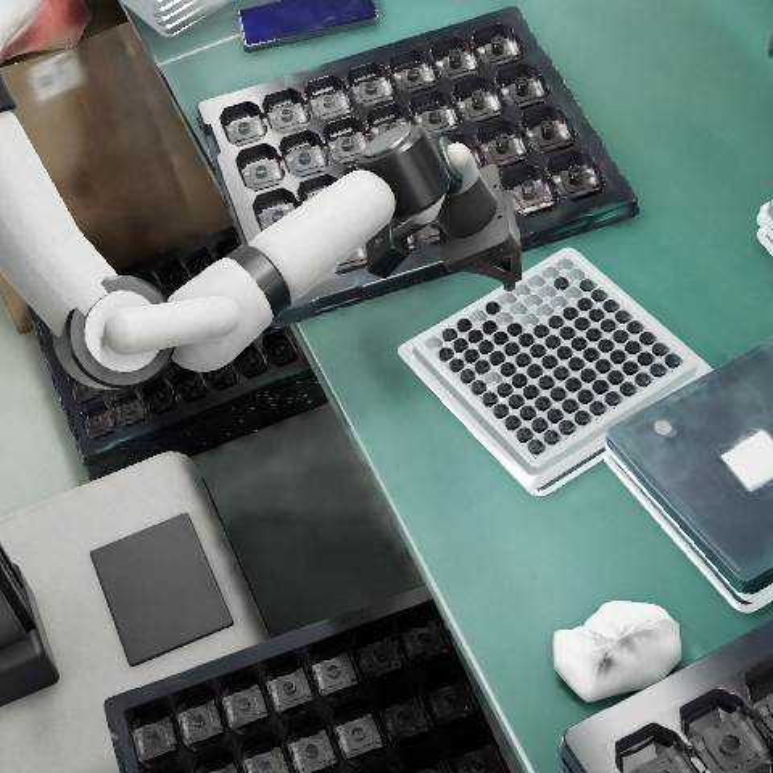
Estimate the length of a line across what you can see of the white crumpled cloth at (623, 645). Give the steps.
Physical span ~ 10.9 cm
Opposite edges: (554, 664), (679, 631)
Span in the image = sqrt((679 - 554)**2 + (664 - 631)**2) = 129 px
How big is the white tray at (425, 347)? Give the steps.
Physical span ~ 21.3 cm
Opposite edges: (468, 429), (630, 297)
Span in the image = sqrt((630 - 468)**2 + (429 - 297)**2) = 209 px
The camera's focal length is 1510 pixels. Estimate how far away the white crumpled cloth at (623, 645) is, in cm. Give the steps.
Depth = focal length * physical span / span in the image = 1510 * 10.9 / 129 = 127.6 cm
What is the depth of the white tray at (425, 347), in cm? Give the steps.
Depth = focal length * physical span / span in the image = 1510 * 21.3 / 209 = 153.9 cm
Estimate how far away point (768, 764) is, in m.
1.027
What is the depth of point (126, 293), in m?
1.160
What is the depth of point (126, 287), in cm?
116.5
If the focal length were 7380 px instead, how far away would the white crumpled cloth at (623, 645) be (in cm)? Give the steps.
Depth = focal length * physical span / span in the image = 7380 * 10.9 / 129 = 623.6 cm
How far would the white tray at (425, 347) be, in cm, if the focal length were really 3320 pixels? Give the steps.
Depth = focal length * physical span / span in the image = 3320 * 21.3 / 209 = 338.4 cm
